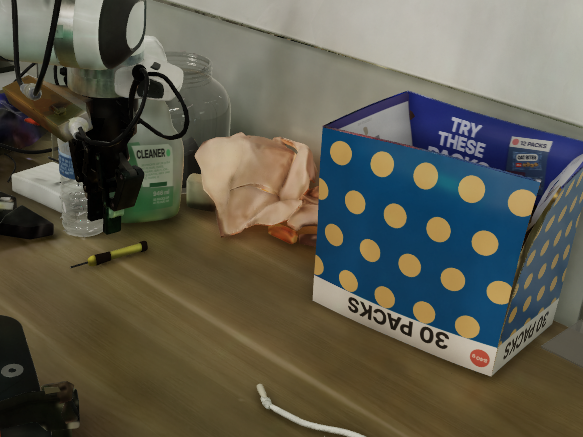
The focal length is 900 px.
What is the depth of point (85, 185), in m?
1.105
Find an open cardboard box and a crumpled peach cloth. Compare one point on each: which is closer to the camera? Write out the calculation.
Open cardboard box: pixel (433, 229), depth: about 94.7 cm
Crumpled peach cloth: pixel (233, 180), depth: about 126.3 cm
Depths: 94.7 < 126.3
Closer: open cardboard box
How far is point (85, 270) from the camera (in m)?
1.142
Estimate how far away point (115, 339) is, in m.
1.004
